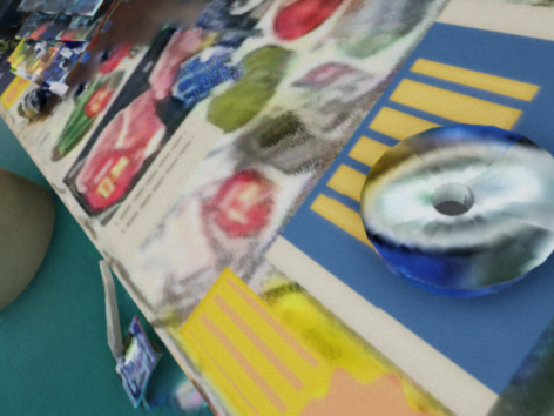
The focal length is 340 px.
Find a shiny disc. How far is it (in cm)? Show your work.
Pixel: (451, 217)
Edge pixels: (385, 264), (544, 150)
Size in pixels = sqrt((544 - 385)^2 + (264 - 150)^2) = 196 px
Physical size ≈ 3.9 cm
Distance from the camera = focal length * physical size / size in pixels = 340 * 3.9 / 196 = 6.8 cm
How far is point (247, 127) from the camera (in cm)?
12.7
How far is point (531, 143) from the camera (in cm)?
6.9
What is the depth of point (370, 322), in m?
0.084
